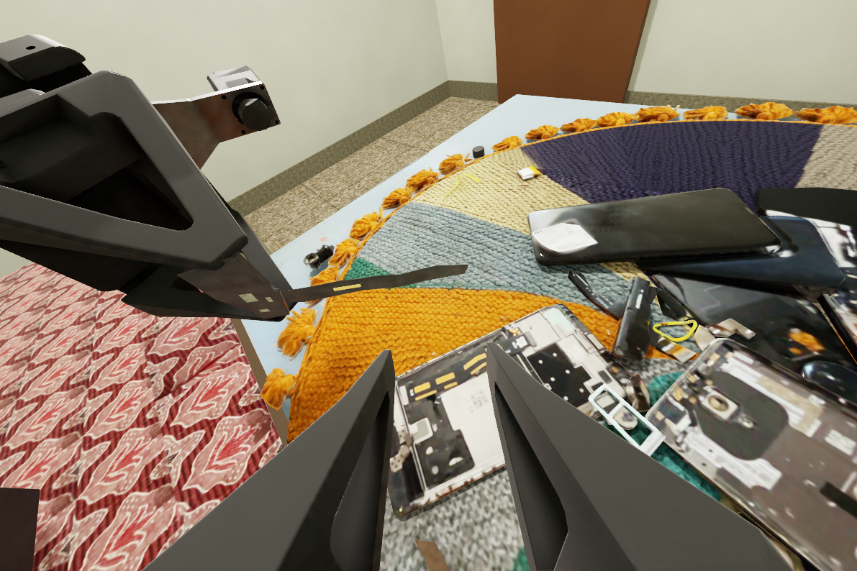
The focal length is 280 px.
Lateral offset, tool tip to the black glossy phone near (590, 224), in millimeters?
right: 131
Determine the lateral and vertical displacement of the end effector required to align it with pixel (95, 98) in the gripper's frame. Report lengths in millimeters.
left: 114 / up: 89
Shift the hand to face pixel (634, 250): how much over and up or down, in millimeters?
right: 146 / up: 1
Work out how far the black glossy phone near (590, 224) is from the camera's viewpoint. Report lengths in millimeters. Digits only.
228
